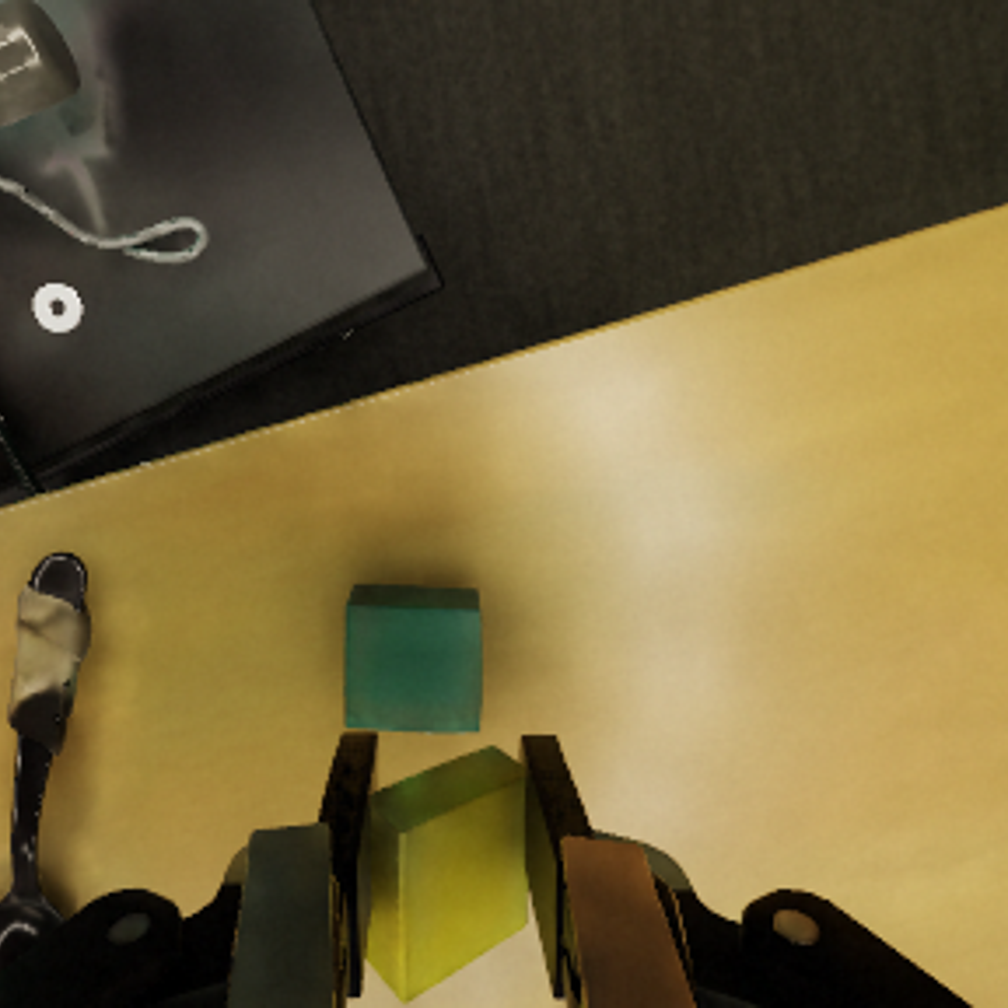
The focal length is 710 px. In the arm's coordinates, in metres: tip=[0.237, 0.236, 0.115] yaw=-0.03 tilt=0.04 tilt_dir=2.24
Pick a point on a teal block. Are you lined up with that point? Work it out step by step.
Teal block: at (425, 631)
Where the gripper would land: (448, 686)
Error right in the image ≈ -0.006 m
Error up in the image ≈ 0.015 m
Image right, in the arm's axes = (cos(yaw), sin(yaw)) = (cos(-0.03), sin(-0.03)) = (1.000, -0.030)
Image up, in the arm's axes = (-sin(yaw), cos(yaw)) = (0.030, 1.000)
Move = error right × image right + error up × image up = -0.006 × (1.000, -0.030) + 0.015 × (0.030, 1.000) = (-0.006, 0.015) m
Target = tip + move = (0.237, 0.236) + (-0.006, 0.015) = (0.231, 0.251) m
Length of the move = √((-0.006)² + 0.015²) = 0.016 m
Lined up (within 0.02 m)? 0.016 < 0.02, so yes
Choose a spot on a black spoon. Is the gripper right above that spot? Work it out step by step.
Black spoon: at (50, 621)
Where the gripper would land: (448, 686)
Error right in the image ≈ -0.111 m
Error up in the image ≈ 0.010 m
Image right, in the arm's axes = (cos(yaw), sin(yaw)) = (cos(-0.03), sin(-0.03)) = (1.000, -0.030)
Image up, in the arm's axes = (-sin(yaw), cos(yaw)) = (0.030, 1.000)
Move = error right × image right + error up × image up = -0.111 × (1.000, -0.030) + 0.010 × (0.030, 1.000) = (-0.111, 0.013) m
Target = tip + move = (0.237, 0.236) + (-0.111, 0.013) = (0.126, 0.249) m
Length of the move = √((-0.111)² + 0.013²) = 0.112 m
Lined up (within 0.02 m)? 0.112 ≥ 0.02, so no
